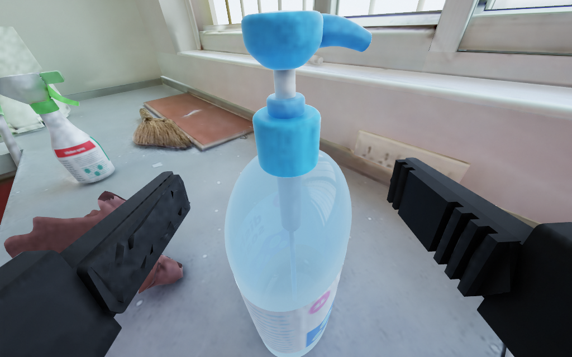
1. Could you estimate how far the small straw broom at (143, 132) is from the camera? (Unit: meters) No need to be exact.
0.62 meters
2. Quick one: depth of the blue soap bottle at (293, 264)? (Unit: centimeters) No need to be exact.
10 centimeters
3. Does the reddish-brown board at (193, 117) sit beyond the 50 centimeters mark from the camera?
yes
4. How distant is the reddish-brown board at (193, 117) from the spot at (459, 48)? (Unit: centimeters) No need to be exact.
73 centimeters
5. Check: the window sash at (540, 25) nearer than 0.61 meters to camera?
yes
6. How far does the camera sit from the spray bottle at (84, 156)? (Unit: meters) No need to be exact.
0.43 meters
